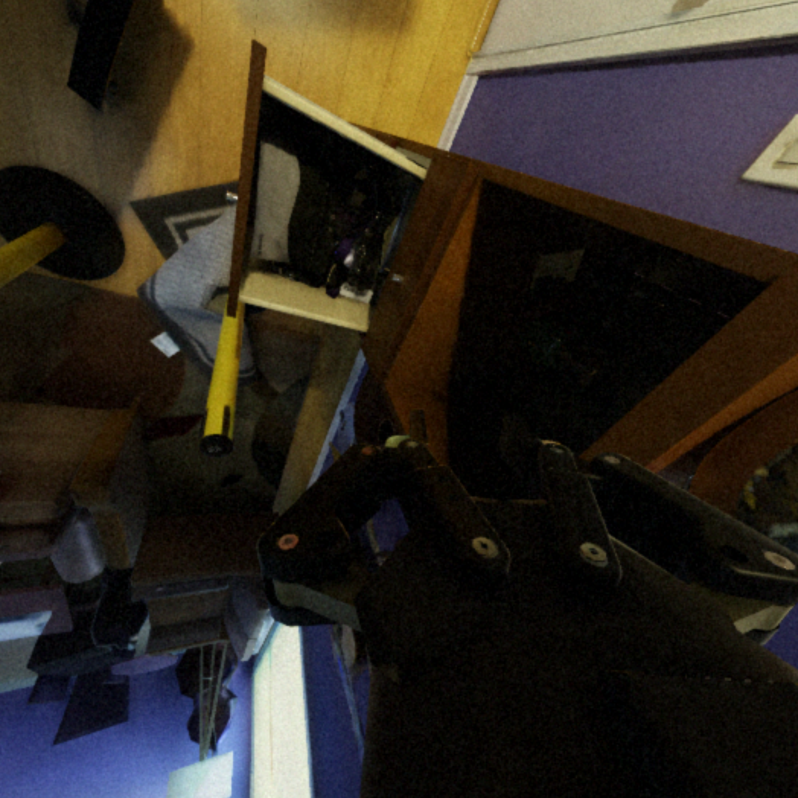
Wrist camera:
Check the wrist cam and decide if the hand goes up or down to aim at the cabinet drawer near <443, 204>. up
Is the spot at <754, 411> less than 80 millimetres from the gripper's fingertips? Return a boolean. false
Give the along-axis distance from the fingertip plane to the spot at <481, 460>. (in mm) 301 millimetres
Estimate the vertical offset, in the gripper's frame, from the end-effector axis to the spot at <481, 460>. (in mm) down: 212 millimetres
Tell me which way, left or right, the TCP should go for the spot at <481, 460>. right
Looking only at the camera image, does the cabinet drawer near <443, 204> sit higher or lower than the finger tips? higher
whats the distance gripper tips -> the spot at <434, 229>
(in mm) 397 millimetres
